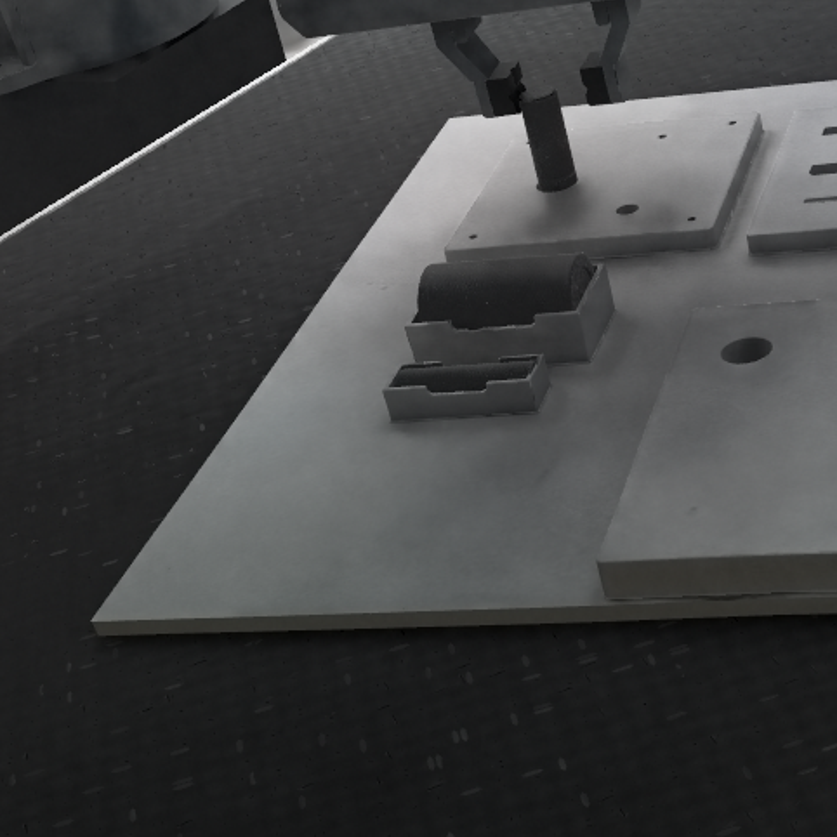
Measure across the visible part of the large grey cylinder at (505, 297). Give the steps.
Actual size ≈ 2.5 cm
Edges: (503, 258), (508, 326)
Size in pixels = √((508 − 503)² + (326 − 258)²) = 68 px
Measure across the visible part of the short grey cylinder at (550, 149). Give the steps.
Actual size ≈ 4.3 cm
Edges: (535, 87), (560, 190)
Size in pixels = √((560 − 535)² + (190 − 87)²) = 106 px
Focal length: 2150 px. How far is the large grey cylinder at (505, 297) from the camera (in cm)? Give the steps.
Distance from the camera = focal length × actual size ÷ size in pixels = 2150 × 2.5 ÷ 68 = 79.0 cm
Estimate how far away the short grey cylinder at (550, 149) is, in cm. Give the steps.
Distance from the camera = focal length × actual size ÷ size in pixels = 2150 × 4.3 ÷ 106 = 87.2 cm
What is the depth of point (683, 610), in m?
0.617
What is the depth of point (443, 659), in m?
0.626
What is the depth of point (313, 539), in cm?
68.6
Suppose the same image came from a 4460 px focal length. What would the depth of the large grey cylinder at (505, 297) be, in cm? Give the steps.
Distance from the camera = focal length × actual size ÷ size in pixels = 4460 × 2.5 ÷ 68 = 164.0 cm
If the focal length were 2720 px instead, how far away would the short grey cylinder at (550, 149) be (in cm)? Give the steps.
Distance from the camera = focal length × actual size ÷ size in pixels = 2720 × 4.3 ÷ 106 = 110.3 cm
